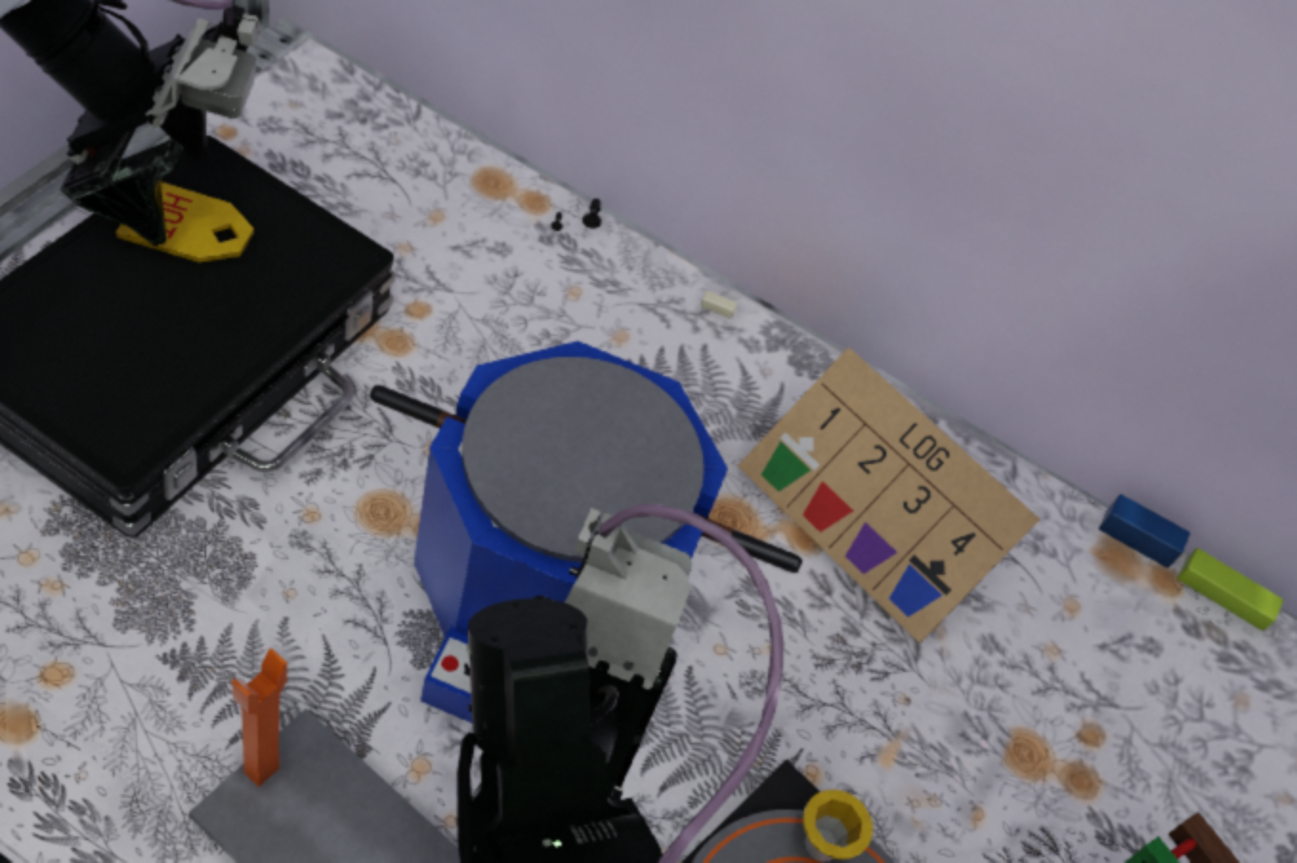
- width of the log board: 5.0 inches
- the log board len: 7.7 inches
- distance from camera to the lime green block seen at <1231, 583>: 46.8 inches
